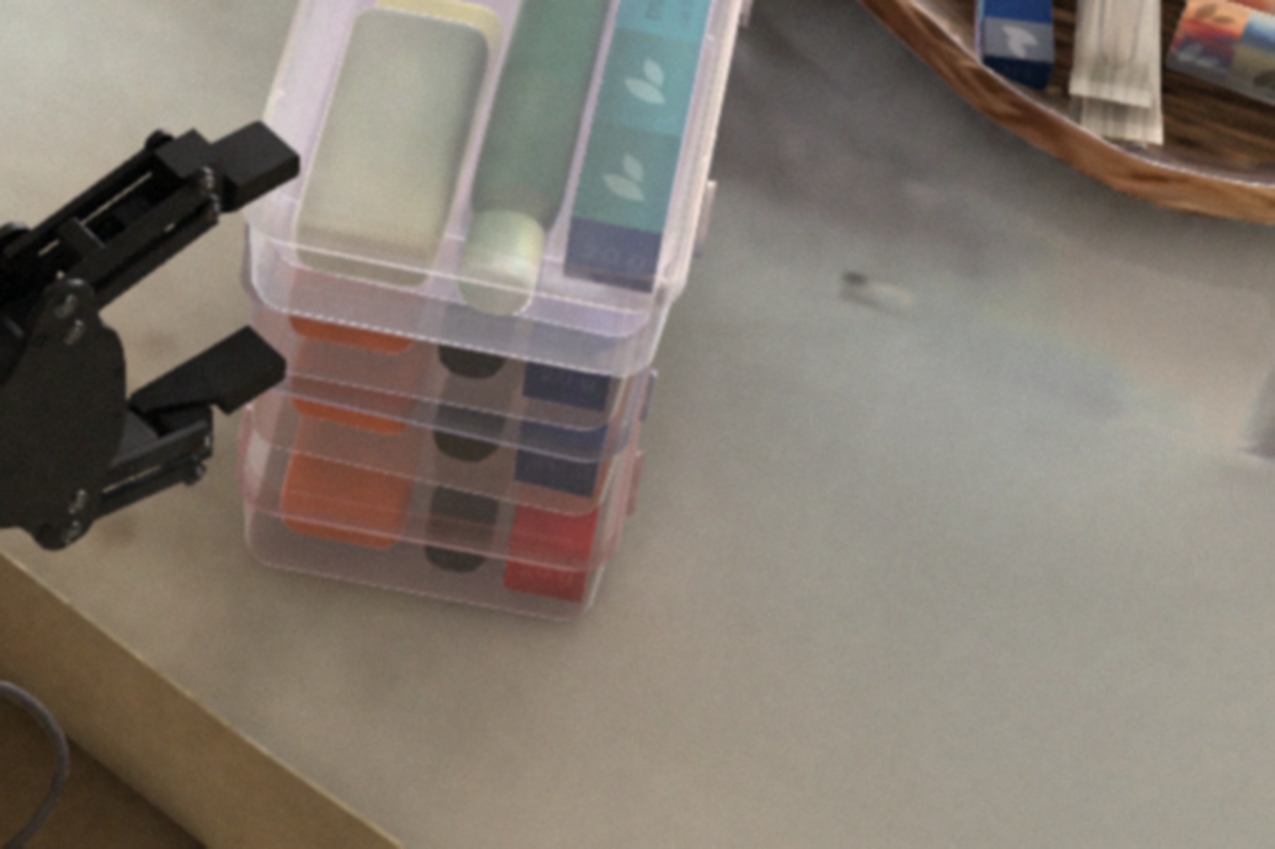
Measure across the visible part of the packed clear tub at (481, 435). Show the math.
Real size ≈ 10.1 cm
Edges: (277, 447), (628, 439)
Apparent size = √((628 − 277)² + (447 − 439)²) = 351 px
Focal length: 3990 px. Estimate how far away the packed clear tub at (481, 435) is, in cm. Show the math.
Distance from the camera = focal length × real size / apparent size = 3990 × 10.1 / 351 = 114.8 cm
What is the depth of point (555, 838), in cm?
107.8
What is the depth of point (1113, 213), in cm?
124.1
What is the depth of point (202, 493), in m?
1.145
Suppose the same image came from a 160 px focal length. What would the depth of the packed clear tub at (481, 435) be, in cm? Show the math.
Distance from the camera = focal length × real size / apparent size = 160 × 10.1 / 351 = 4.6 cm
